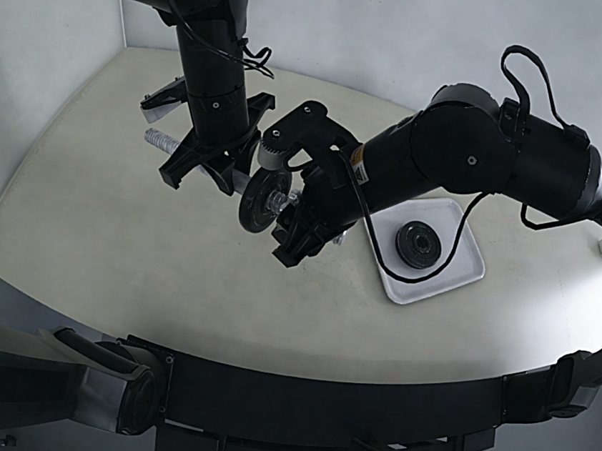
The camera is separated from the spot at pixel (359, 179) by 0.205 m.
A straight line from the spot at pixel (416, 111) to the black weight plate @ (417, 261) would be 0.499 m long.
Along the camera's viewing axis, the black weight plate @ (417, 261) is 0.453 m out.
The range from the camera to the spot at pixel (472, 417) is 0.334 m.
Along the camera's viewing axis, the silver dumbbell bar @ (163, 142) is 0.373 m out.
